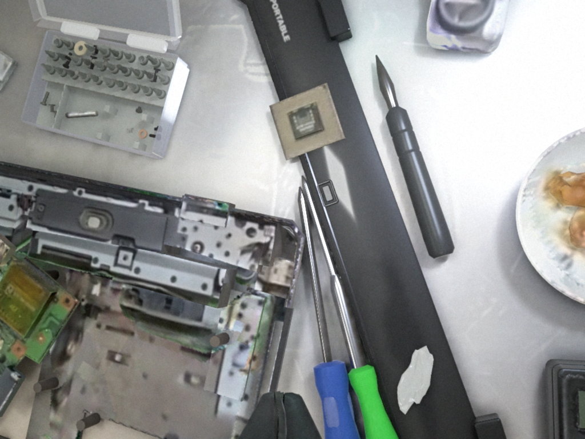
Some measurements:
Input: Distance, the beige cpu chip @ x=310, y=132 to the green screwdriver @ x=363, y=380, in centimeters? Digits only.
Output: 13.6
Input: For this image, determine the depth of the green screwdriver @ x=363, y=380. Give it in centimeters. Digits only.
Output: 26.5
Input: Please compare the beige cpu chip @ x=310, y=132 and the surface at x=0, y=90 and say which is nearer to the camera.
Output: beige cpu chip @ x=310, y=132
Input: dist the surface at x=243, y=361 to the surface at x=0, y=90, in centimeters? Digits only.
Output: 24.9
